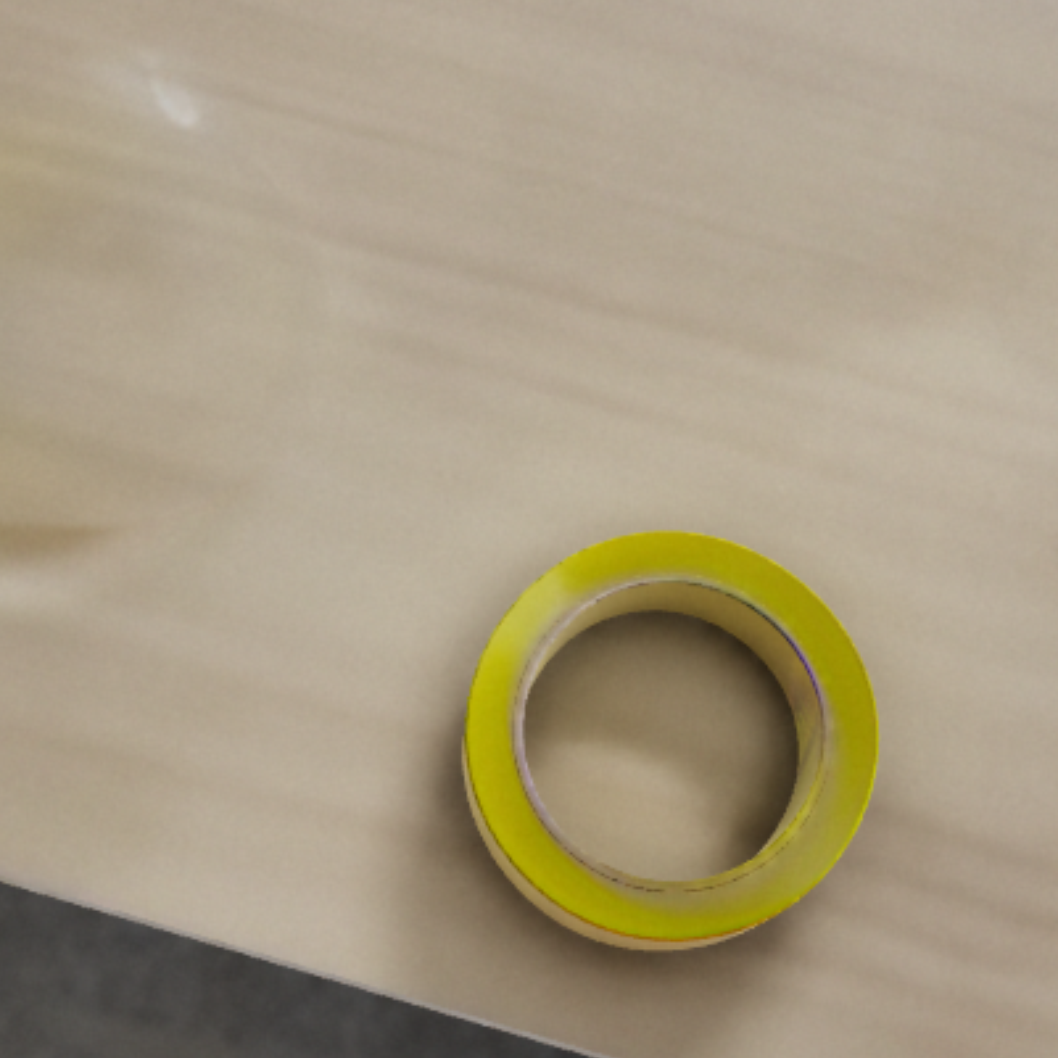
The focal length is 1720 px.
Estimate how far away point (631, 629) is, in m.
0.482
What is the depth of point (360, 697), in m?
0.474
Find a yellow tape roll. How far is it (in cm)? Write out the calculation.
Location: (824, 687)
Endpoints: (518, 888), (814, 592)
Size in the image = √((814 - 518)² + (888 - 592)²) = 419 px
True size ≈ 10.9 cm
Depth = focal length · true size / size in the image = 1720 · 10.9 / 419 = 44.7 cm
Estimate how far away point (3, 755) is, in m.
0.467
